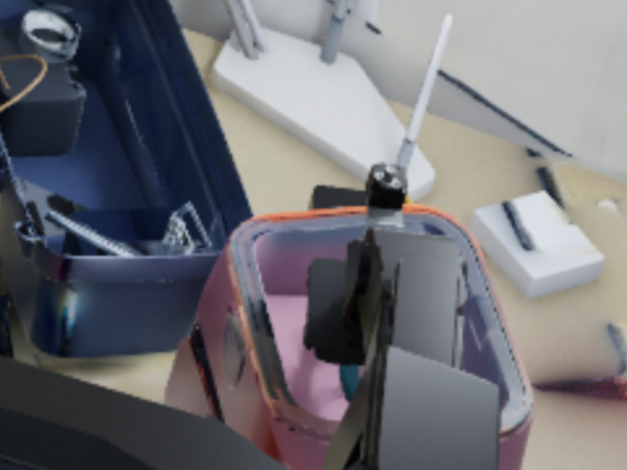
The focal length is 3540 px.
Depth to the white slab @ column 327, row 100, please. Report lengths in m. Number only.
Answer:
3.03
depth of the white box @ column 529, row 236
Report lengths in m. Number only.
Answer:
2.95
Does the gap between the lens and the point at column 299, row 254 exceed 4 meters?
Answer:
Nope.
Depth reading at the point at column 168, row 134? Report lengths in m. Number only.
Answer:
2.87
